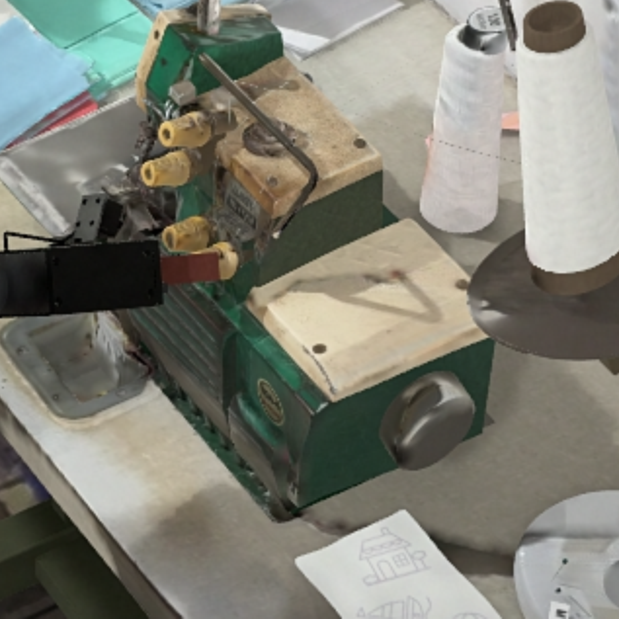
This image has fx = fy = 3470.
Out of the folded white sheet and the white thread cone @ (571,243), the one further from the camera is the folded white sheet.
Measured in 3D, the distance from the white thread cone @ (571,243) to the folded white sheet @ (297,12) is 2.6 ft.
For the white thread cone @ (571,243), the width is 0.2 ft.
